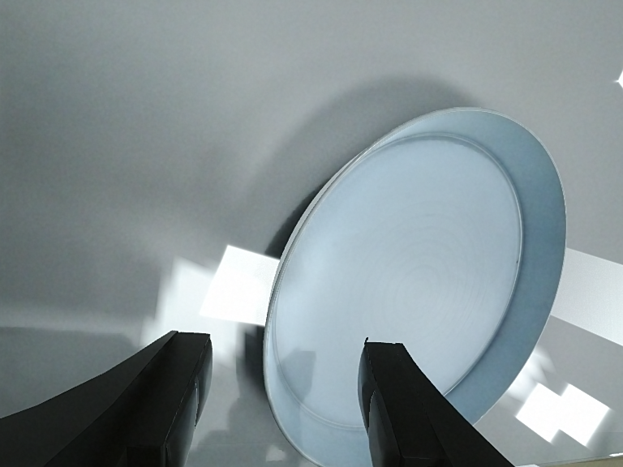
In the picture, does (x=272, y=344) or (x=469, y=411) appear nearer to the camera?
(x=272, y=344)

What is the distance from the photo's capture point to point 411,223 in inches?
6.63

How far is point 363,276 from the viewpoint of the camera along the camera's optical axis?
16.4cm

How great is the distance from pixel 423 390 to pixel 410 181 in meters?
0.095

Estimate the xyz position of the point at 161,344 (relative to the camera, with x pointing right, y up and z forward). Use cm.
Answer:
(-4.0, -3.0, 9.7)

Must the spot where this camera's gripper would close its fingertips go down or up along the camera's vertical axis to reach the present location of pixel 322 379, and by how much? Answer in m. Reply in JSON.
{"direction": "down", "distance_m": 0.028}

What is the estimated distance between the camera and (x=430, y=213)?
17.2 centimetres

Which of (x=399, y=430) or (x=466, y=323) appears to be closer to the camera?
(x=399, y=430)

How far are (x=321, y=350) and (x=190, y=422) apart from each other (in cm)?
8.8

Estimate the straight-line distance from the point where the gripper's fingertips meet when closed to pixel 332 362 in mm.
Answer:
59

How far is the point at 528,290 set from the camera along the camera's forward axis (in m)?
0.215

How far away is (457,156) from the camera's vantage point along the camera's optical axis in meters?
0.170

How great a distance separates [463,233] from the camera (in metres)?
0.186

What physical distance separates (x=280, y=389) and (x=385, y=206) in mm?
91

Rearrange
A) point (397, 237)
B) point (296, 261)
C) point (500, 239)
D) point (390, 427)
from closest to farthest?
point (390, 427)
point (296, 261)
point (397, 237)
point (500, 239)

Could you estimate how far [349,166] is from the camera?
0.122 metres

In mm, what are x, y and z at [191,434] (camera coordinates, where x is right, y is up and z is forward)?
(-29, -48, 85)

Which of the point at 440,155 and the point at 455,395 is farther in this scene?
the point at 455,395

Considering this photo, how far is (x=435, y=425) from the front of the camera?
81mm

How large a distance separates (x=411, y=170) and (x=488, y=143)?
0.044 m

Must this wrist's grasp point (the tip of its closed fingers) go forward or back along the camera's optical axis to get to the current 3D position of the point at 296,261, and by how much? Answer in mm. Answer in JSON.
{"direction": "forward", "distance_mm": 28}

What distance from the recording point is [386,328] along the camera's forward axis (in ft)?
0.590

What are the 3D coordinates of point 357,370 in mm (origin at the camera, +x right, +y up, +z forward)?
(23, -68, 178)

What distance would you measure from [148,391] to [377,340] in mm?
120

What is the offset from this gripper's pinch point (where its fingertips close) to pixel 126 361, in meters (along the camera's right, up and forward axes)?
(-0.036, 0.011, -0.032)

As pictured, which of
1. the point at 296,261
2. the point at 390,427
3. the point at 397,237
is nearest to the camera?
the point at 390,427
